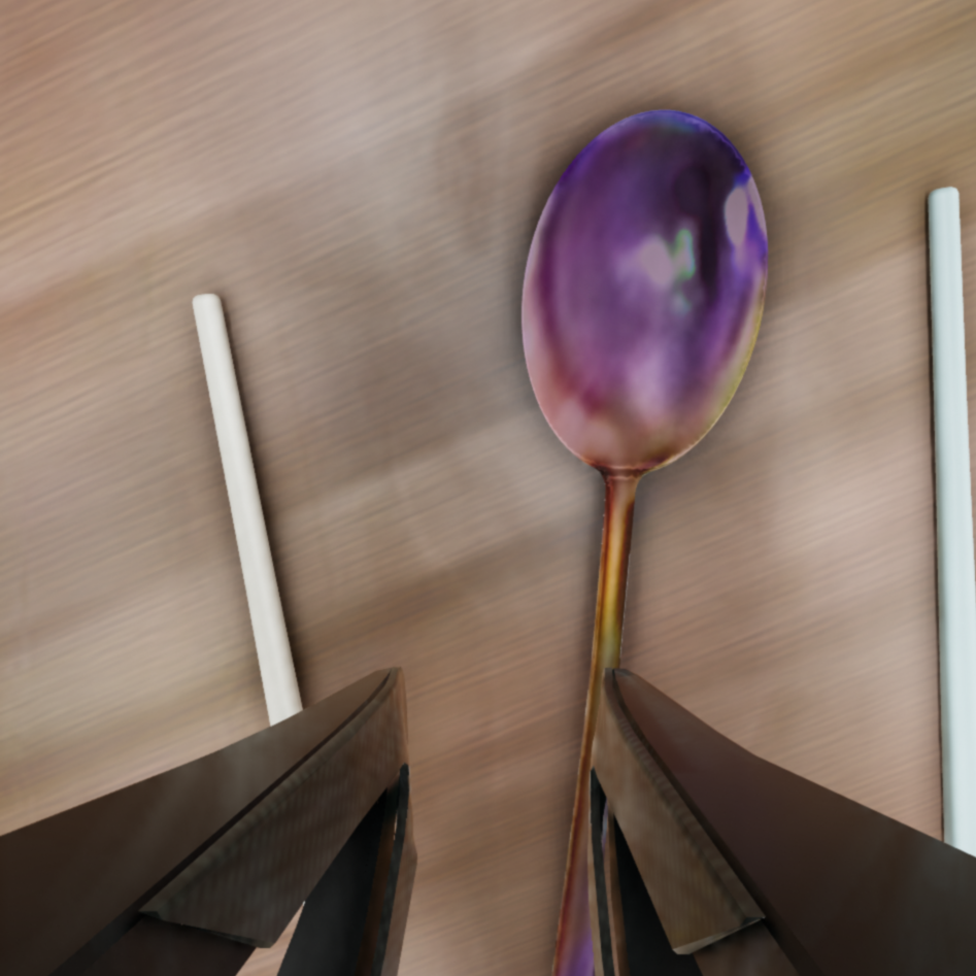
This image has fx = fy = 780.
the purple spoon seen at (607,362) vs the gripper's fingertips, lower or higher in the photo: Higher
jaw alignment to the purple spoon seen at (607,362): 18 millimetres to the right and 35 millimetres up
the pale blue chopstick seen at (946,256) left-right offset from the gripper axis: 74 millimetres to the right
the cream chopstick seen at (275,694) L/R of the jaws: Left
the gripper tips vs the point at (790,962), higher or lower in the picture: Higher
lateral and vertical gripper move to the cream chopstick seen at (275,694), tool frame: 43 millimetres to the left and 26 millimetres down
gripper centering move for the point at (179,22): 53 millimetres to the left and 89 millimetres up
